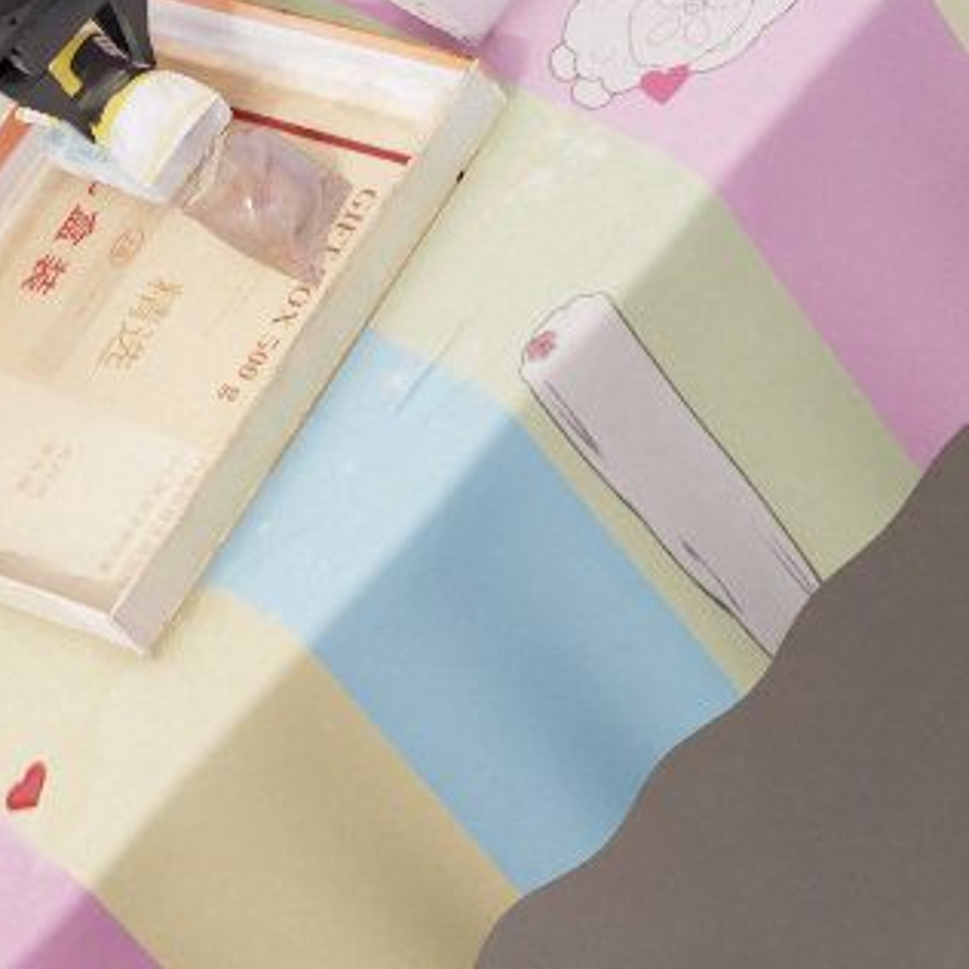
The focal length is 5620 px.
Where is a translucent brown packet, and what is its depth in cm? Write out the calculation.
Pixel: (283, 234)
Opposite edges: (205, 162), (328, 233)
Apparent size = √((328 − 205)² + (233 − 162)²) = 142 px
Real size ≈ 6.3 cm
Distance from the camera = focal length × real size ÷ apparent size = 5620 × 6.3 ÷ 142 = 249.3 cm
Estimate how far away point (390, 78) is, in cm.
253.4
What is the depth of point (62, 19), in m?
2.470
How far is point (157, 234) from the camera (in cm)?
255.1
